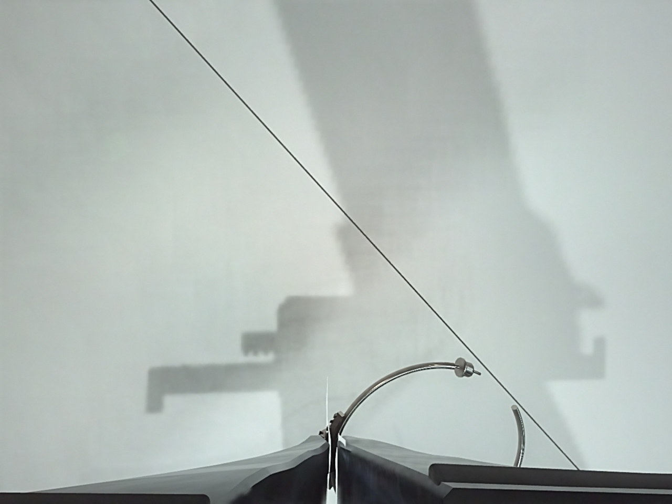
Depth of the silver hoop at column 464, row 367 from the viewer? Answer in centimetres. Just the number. 8.5
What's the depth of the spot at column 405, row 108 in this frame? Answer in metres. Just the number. 0.130
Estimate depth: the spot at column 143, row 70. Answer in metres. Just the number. 0.121
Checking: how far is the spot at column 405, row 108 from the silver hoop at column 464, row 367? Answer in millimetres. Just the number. 94
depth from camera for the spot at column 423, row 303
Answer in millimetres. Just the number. 137
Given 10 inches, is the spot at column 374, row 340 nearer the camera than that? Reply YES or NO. YES
